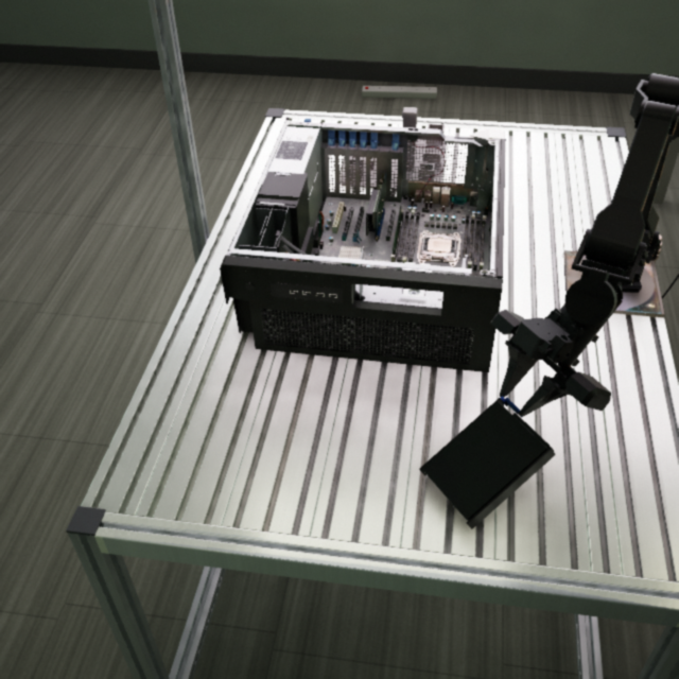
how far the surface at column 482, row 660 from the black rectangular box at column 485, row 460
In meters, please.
0.86 meters

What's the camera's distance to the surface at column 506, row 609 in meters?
1.81 meters

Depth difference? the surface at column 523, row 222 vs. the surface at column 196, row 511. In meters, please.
0.47 meters

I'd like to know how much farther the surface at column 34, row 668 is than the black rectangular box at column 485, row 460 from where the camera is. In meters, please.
0.67 meters

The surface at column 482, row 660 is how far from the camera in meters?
1.73 meters

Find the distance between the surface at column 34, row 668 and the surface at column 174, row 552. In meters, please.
0.92 meters

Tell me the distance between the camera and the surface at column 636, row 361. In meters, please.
1.29 meters

